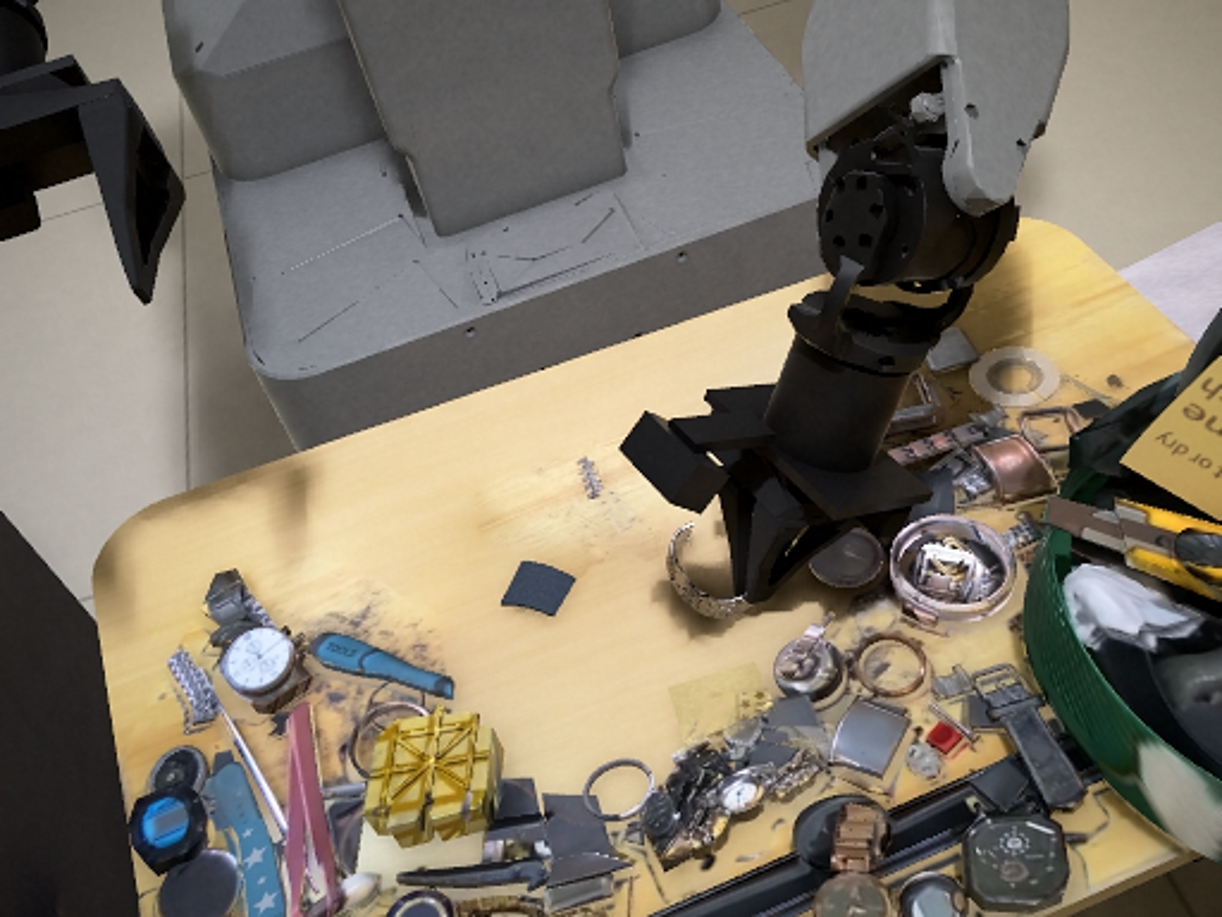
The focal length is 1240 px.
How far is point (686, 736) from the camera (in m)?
0.622
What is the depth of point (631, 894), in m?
0.576
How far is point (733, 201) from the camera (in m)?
0.962
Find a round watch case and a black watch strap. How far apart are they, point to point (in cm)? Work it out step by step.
Round watch case: at (970, 612), depth ≈ 63.5 cm
Black watch strap: at (1060, 777), depth ≈ 56.9 cm
Difference across the image ≈ 7.1 cm
Depth difference = 63.5 - 56.9 = 6.6 cm
Distance = √(difference across the image² + depth difference²) = √(7.1² + 6.6²) = 9.7 cm
